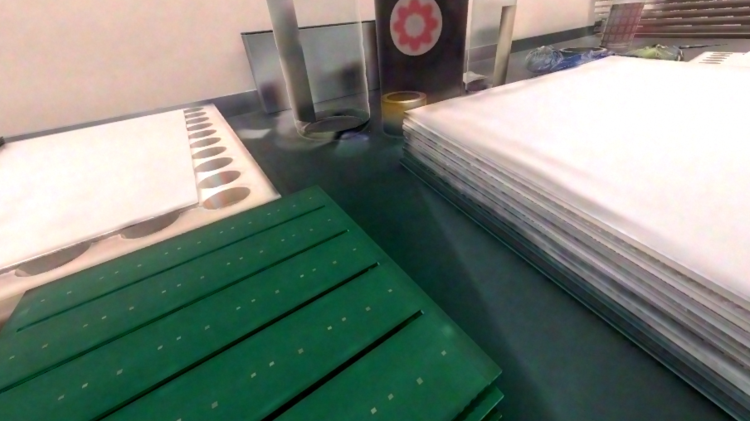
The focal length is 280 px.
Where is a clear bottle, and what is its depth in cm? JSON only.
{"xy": [494, 27], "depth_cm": 38.5}
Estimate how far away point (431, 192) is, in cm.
22.8
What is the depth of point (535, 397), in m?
0.10
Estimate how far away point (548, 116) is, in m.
0.20
